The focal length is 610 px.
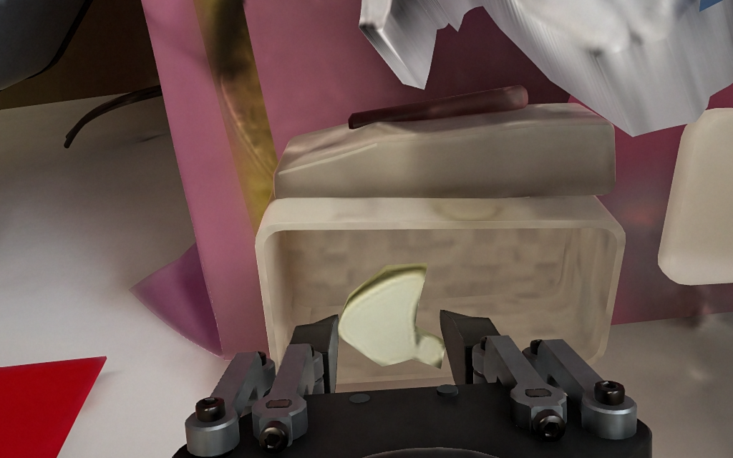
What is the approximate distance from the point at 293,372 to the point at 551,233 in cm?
17.9

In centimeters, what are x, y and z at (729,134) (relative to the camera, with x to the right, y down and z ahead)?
(14.7, -3.8, 24.8)

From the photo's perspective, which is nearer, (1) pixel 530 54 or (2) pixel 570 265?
(1) pixel 530 54

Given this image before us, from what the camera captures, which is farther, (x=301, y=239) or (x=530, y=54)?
(x=301, y=239)

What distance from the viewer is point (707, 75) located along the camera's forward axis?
0.568 ft

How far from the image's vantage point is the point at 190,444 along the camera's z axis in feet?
0.377

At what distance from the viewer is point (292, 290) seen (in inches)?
11.55

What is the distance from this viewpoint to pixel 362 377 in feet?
0.818

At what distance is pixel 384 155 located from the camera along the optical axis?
0.230 m

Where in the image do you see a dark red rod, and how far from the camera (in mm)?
(426, 108), 248 mm

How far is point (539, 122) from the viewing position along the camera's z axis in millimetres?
226

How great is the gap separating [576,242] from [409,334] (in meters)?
0.092

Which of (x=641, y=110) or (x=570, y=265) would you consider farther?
(x=570, y=265)

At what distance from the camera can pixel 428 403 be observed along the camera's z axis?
0.134 meters

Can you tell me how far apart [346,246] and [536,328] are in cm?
9.3

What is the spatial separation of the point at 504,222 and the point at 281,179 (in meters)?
0.085

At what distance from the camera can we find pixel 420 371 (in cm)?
25.0

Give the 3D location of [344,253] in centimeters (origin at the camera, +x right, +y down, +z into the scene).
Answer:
(-1.0, 1.2, 28.5)
